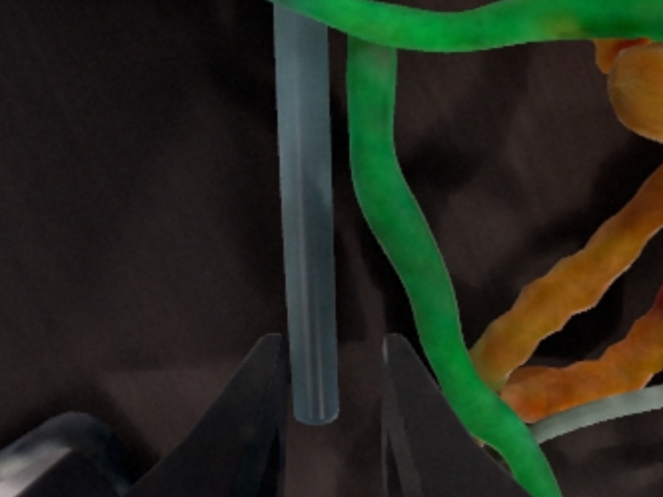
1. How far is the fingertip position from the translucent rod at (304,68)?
47mm.
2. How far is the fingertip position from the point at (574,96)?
63mm.
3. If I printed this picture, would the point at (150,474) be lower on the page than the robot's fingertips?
Yes.
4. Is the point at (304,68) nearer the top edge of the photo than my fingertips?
Yes.
